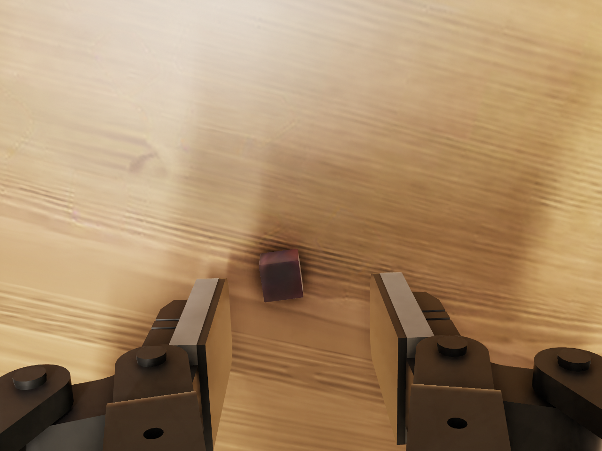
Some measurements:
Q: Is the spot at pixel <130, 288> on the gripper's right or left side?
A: left
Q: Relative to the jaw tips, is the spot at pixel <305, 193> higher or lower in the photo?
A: higher
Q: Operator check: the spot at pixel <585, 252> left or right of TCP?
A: right
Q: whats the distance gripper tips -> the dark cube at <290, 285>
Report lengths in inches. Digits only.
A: 1.2
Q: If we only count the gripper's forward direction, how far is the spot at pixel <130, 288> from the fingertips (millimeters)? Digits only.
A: 41
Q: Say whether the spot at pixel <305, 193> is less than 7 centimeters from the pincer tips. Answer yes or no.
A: yes
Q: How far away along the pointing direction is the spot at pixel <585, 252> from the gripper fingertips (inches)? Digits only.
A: 1.6
